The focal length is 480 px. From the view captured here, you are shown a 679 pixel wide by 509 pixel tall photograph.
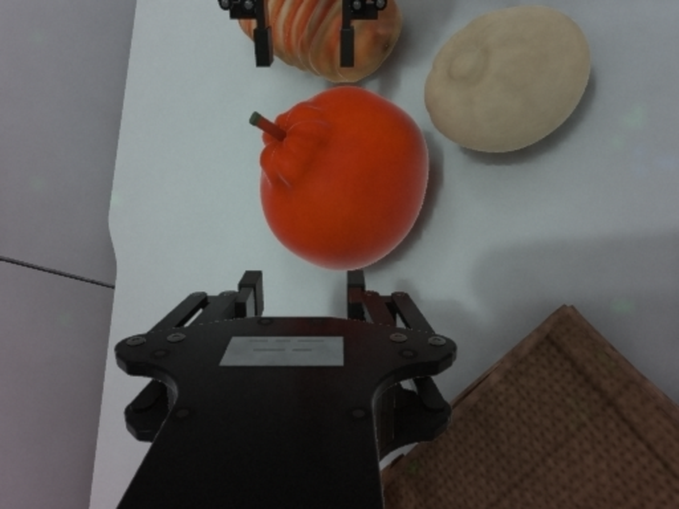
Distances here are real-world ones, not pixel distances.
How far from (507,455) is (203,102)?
34.5cm

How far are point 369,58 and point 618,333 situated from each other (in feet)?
0.61

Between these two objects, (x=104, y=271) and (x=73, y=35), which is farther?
(x=73, y=35)

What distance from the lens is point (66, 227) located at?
0.40m

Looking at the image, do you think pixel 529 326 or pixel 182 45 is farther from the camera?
pixel 182 45

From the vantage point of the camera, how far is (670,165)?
18.2 cm

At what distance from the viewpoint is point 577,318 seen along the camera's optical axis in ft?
0.52

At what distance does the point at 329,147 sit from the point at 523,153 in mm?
89

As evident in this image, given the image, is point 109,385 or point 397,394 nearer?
point 397,394

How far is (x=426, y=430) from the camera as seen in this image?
0.409 ft

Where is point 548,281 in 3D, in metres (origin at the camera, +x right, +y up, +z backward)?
(0.084, -0.011, -0.195)

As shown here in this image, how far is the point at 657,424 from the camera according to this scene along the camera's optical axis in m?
0.14

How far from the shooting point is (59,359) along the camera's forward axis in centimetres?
36.6

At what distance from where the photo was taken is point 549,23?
183 mm

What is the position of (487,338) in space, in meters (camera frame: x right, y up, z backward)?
(0.062, -0.035, -0.203)

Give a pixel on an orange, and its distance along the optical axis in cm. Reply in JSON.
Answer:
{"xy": [352, 149], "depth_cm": 19.5}

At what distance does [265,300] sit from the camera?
28.6 centimetres

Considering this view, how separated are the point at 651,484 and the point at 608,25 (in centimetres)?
18.4
